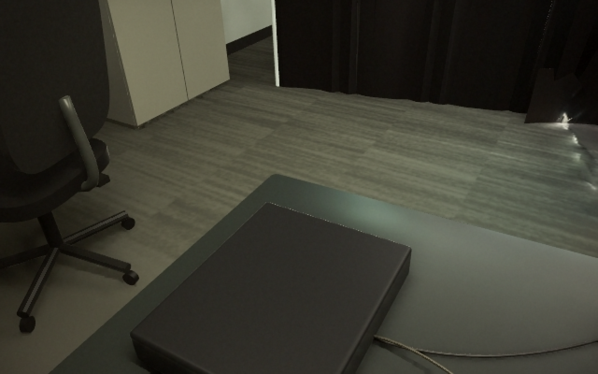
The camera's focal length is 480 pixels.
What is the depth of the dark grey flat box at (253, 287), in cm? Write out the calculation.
Real span ≈ 32.2 cm
Opposite edges: (175, 287), (400, 287)
Apparent span = 400 − 175 = 225 px
Distance from the camera = focal length × real span ÷ apparent span = 480 × 32.2 ÷ 225 = 68.7 cm
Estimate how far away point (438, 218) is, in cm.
87.8
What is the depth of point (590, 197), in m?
2.192
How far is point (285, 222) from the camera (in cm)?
79.3
